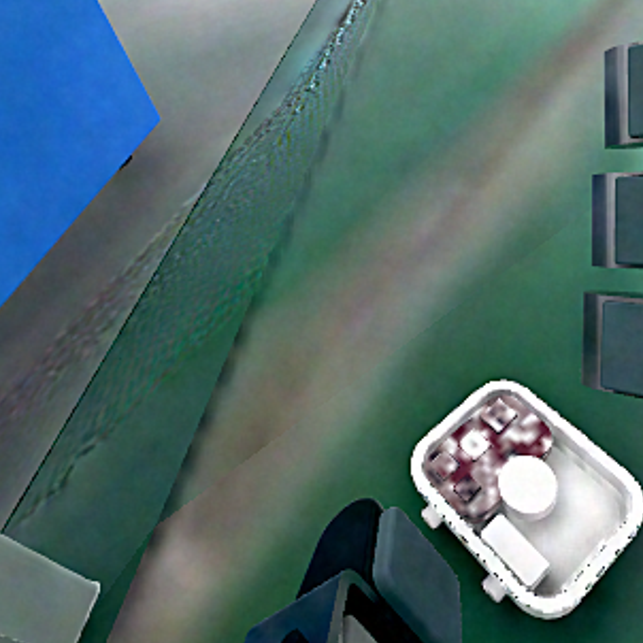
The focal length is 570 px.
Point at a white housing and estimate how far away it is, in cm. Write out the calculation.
Location: (573, 514)
Endpoints: (472, 554), (576, 429)
Span in the image = √((576 − 472)² + (554 − 429)²) = 163 px
True span ≈ 4.1 cm
Distance from the camera = focal length × true span / span in the image = 570 × 4.1 / 163 = 14.3 cm
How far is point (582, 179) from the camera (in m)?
0.240
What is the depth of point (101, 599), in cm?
14.9
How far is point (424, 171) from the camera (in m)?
0.261
